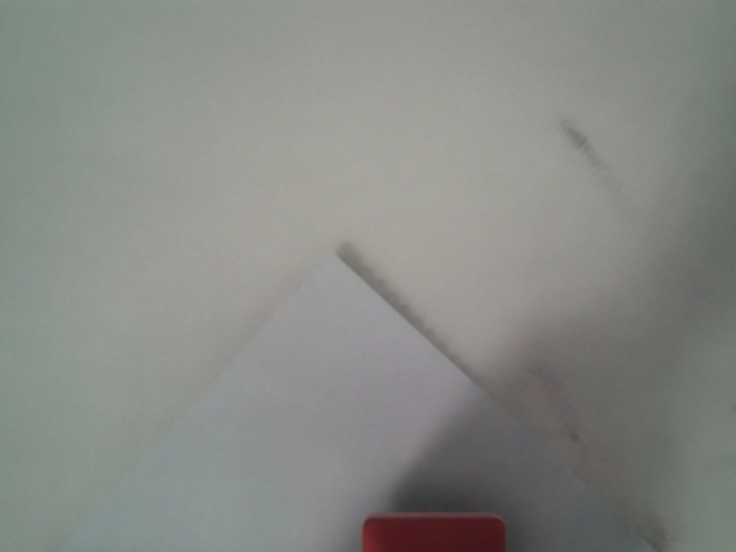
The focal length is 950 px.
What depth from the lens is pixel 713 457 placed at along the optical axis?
0.517 ft

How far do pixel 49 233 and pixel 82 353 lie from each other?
2.2cm

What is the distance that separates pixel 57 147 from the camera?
0.559ft

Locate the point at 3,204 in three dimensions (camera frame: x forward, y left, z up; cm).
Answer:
(16.9, 6.3, 1.2)

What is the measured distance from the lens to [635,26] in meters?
0.17

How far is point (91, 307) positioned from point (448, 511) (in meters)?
0.07

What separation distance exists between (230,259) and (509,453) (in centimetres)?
5.8

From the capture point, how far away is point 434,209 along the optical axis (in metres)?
0.17

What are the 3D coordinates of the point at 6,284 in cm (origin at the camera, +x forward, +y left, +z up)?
(16.7, 6.2, -0.1)

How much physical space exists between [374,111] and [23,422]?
0.263 feet

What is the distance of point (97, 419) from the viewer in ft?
0.53

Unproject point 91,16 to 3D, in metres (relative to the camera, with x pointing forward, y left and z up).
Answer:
(0.174, 0.050, 0.047)

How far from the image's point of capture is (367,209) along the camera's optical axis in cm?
16.7

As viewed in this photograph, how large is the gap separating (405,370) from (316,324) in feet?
0.06

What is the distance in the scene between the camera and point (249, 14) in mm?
173

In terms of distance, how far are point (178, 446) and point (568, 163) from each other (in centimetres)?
8.3

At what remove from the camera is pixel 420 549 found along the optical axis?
13.6 centimetres

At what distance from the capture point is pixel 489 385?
16.1 cm
